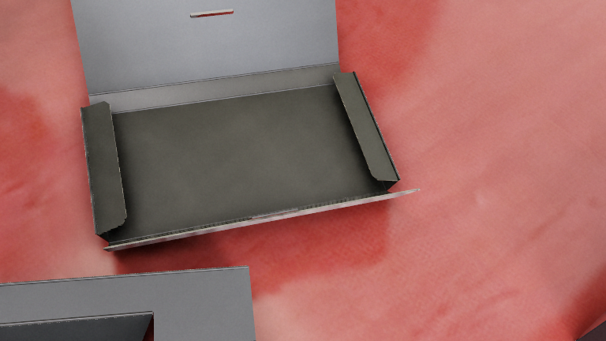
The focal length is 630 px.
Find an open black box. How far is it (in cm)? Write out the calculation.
Position in the image: (173, 172)
Endpoints: (82, 127), (357, 75)
Apparent size = √((357 - 82)² + (127 - 75)²) = 280 px
Real size ≈ 18.4 cm
Depth = focal length × real size / apparent size = 630 × 18.4 / 280 = 41.4 cm
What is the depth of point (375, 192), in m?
0.398
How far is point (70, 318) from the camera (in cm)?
28.1
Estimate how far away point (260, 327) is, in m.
0.343
